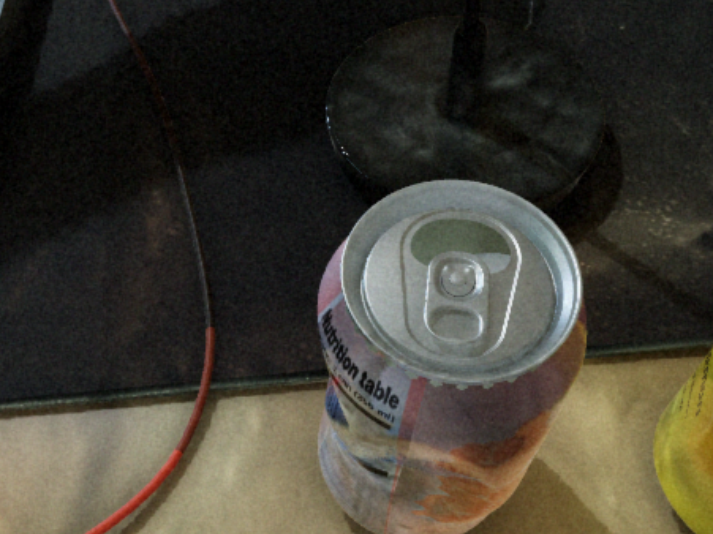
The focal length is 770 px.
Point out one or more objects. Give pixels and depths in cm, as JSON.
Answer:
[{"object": "black desk lamp", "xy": [513, 95], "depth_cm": 34.6}, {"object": "pink can", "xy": [446, 422], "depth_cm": 16.9}, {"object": "black desk mat", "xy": [52, 228], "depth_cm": 32.7}]

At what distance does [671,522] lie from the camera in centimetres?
26.5

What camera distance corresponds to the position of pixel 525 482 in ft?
0.890

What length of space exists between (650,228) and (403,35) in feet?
0.470

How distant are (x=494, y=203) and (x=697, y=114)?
220mm

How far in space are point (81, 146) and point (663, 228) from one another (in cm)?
26.2

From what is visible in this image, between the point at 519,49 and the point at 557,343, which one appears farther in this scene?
the point at 519,49

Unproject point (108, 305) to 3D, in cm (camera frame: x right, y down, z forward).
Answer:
(-10.1, 1.6, 30.5)

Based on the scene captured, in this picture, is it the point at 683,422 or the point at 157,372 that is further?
the point at 157,372

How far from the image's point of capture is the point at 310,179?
1.129ft

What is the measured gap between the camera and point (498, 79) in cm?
35.2

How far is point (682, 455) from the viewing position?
0.786 ft

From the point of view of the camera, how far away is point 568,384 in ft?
0.580

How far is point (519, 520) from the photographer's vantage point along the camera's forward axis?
26.4 cm

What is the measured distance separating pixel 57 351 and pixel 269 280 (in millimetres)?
88

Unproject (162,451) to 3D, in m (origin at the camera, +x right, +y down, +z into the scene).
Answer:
(-0.071, 0.067, 0.275)

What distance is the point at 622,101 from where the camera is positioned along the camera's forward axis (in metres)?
0.372

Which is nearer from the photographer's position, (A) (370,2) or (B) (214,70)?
(B) (214,70)
